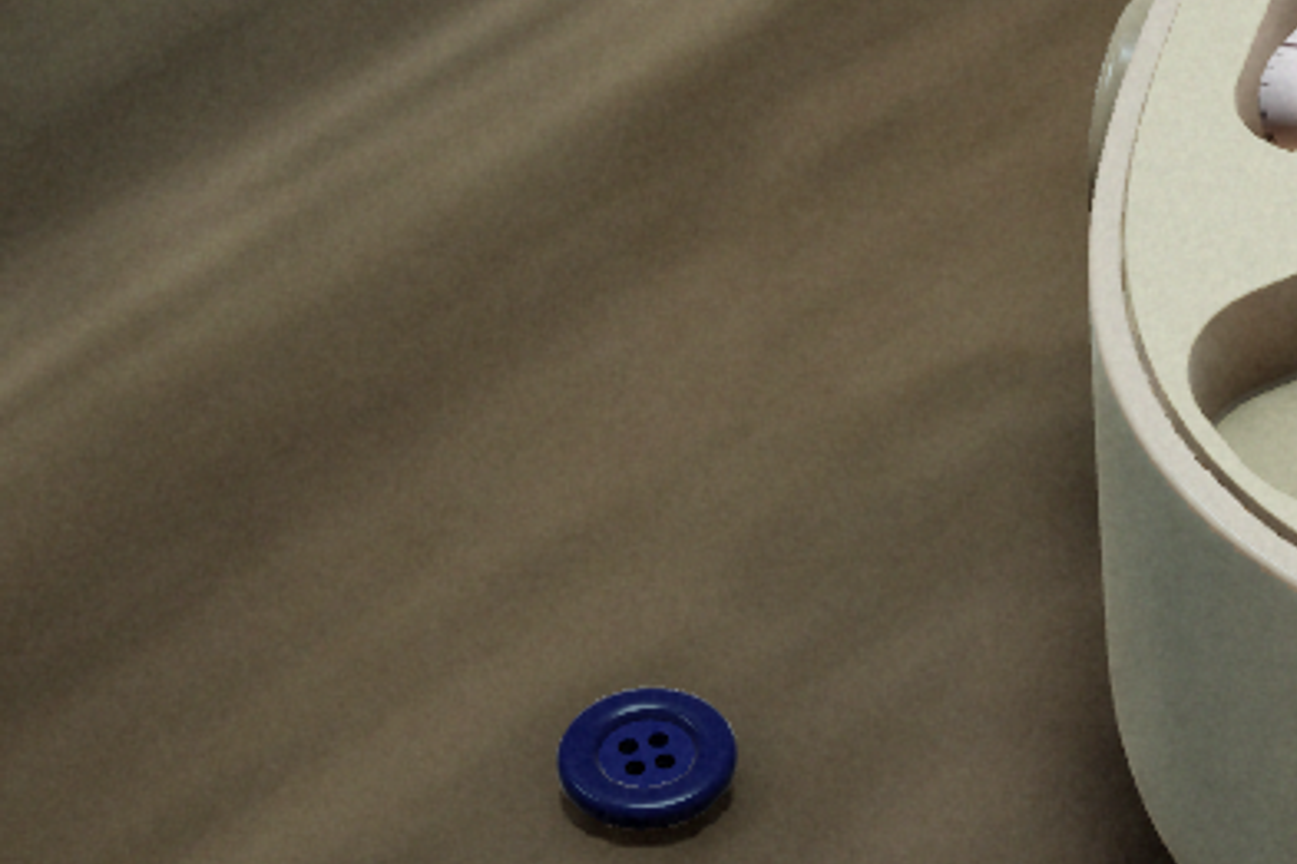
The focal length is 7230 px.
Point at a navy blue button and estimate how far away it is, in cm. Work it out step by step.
Position in the image: (610, 753)
Opposite edges: (555, 759), (737, 759)
Span in the image = 737 − 555 = 182 px
True span ≈ 1.1 cm
Depth = focal length × true span / span in the image = 7230 × 1.1 / 182 = 43.7 cm
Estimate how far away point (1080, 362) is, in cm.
47.6
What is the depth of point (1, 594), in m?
0.460
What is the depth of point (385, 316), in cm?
48.0
